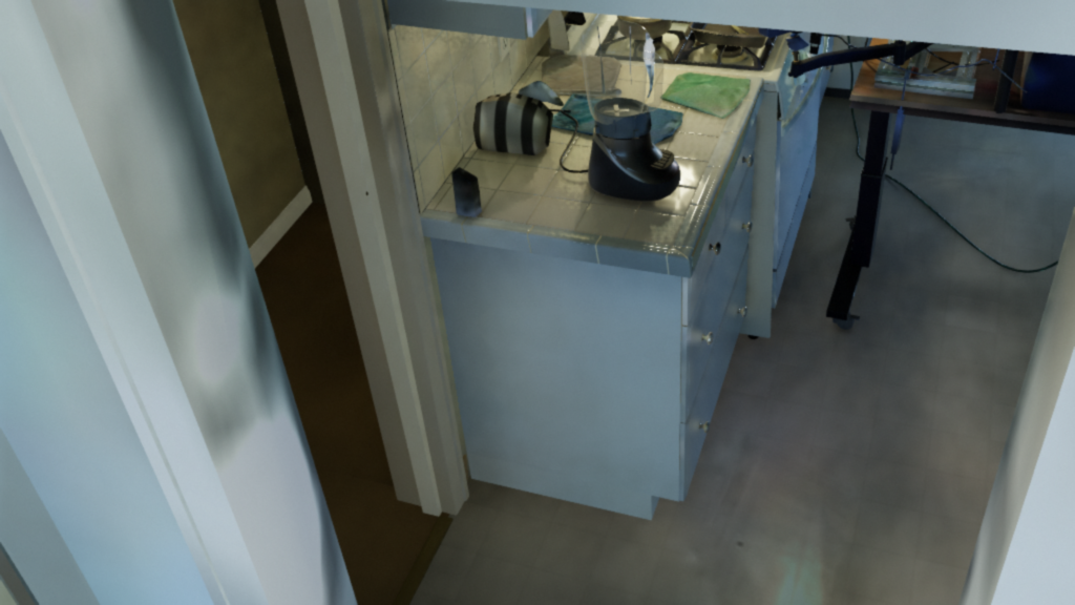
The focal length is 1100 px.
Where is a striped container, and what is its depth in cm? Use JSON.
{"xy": [522, 111], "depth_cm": 254.5}
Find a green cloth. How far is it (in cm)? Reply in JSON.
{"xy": [710, 87], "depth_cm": 279.0}
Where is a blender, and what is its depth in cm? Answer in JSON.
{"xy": [617, 169], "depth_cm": 240.3}
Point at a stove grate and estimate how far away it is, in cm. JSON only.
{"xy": [766, 53], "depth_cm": 291.7}
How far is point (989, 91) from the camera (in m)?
2.827
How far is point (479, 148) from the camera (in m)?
2.659
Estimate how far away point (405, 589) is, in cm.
279.6
